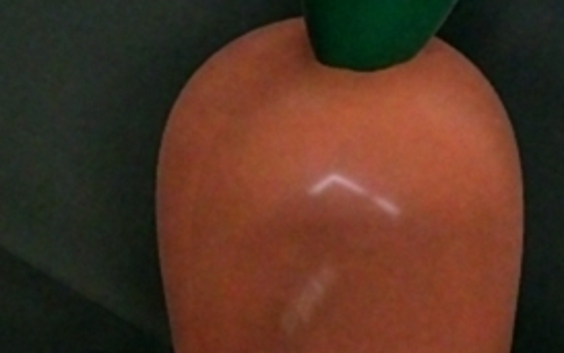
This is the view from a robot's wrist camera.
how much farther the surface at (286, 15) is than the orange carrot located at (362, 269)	2.9cm
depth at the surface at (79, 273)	13.8cm
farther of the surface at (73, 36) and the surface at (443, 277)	the surface at (73, 36)
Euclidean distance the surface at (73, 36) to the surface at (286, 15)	2.6cm
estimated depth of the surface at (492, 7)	11.6cm
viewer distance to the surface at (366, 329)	9.1cm
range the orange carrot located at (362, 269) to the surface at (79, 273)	6.1cm
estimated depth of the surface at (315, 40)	9.0cm
